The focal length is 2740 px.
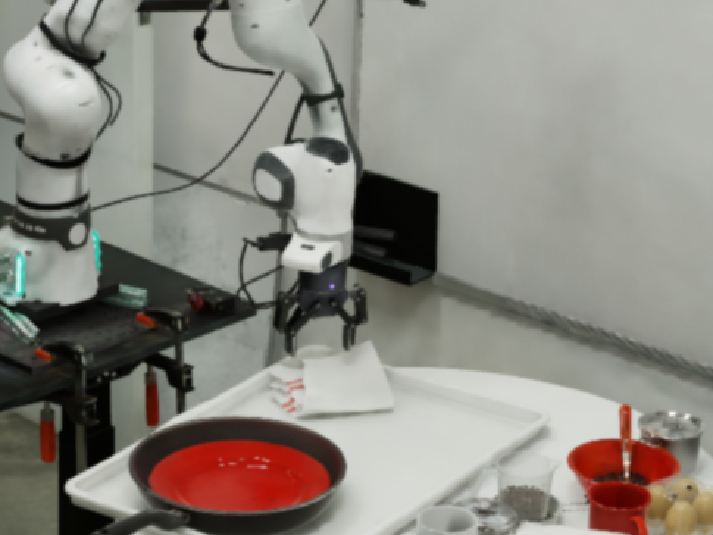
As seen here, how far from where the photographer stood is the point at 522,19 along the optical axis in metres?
4.884

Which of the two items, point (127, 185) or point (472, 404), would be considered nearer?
point (472, 404)

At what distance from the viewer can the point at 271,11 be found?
4.116 meters

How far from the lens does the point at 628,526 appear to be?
378.0 cm

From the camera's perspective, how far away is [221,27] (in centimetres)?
539.6

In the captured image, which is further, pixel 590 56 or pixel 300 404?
pixel 590 56

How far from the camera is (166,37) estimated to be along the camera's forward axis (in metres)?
5.504

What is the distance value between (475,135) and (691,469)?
1.155 meters

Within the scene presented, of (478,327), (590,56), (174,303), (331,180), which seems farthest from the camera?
(478,327)

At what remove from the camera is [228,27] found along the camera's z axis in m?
5.382

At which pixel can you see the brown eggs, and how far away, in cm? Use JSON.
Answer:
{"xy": [666, 490], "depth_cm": 384.8}

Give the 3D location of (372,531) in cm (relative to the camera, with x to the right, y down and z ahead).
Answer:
(2.2, 36.4, 378.1)

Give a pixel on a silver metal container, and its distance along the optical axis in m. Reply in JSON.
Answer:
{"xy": [651, 424], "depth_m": 4.059}

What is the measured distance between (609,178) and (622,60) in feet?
0.724

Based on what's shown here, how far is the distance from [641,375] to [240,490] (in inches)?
47.85

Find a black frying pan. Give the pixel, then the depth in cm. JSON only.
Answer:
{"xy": [184, 513], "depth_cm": 377.5}

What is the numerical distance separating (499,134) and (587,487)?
3.968 ft

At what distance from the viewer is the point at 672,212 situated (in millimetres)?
4780

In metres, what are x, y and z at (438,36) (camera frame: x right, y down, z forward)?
(0.151, -0.424, 5.023)

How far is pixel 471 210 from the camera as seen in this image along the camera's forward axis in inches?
200.20

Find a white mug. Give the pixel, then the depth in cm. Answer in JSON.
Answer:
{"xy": [440, 523], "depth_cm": 372.6}
